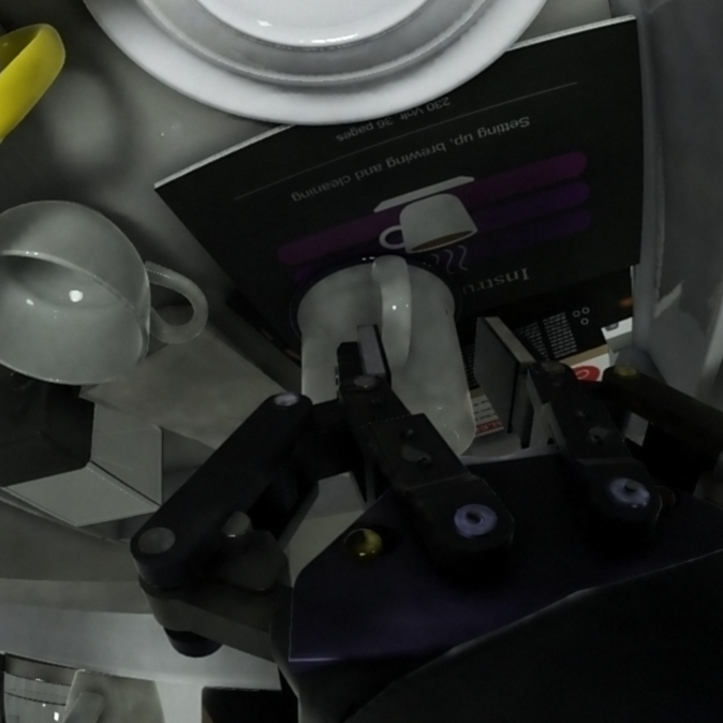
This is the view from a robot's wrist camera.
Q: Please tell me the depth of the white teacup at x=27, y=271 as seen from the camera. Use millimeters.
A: 231mm
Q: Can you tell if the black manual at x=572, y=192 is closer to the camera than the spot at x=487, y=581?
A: no
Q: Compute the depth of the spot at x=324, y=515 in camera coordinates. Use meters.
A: 0.409m
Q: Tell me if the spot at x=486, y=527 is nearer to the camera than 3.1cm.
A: no
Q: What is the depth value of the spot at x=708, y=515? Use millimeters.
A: 74mm
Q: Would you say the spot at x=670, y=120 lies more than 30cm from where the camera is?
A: no
